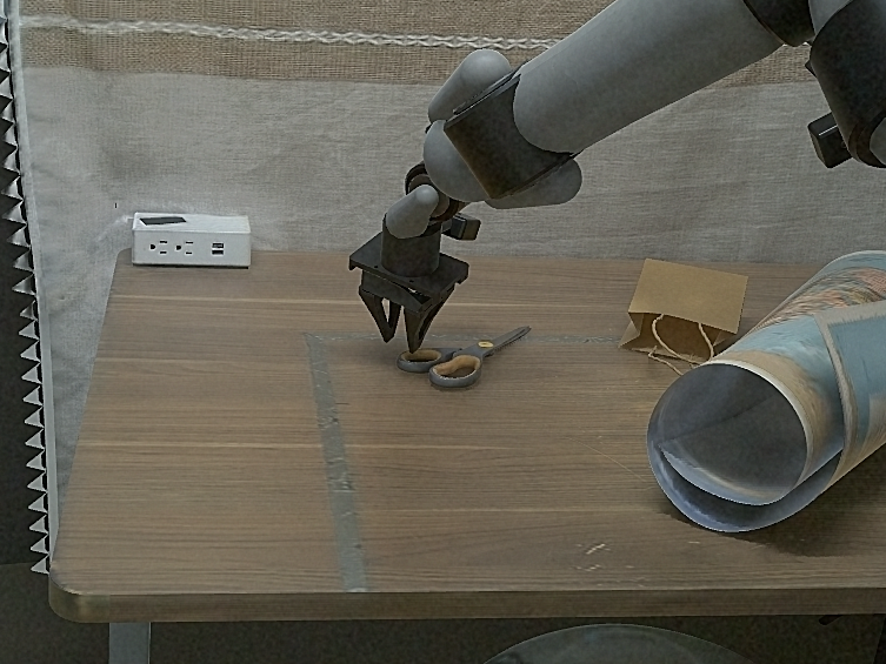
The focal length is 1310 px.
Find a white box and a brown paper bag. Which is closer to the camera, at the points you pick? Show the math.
White box: at (222, 242), depth: about 153.4 cm
Brown paper bag: at (674, 309), depth: about 137.8 cm
Comparison: 137.8 < 153.4
Closer: brown paper bag
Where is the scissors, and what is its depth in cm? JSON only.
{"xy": [440, 364], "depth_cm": 128.9}
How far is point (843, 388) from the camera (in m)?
1.00
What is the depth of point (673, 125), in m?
1.63
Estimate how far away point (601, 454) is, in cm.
116.2
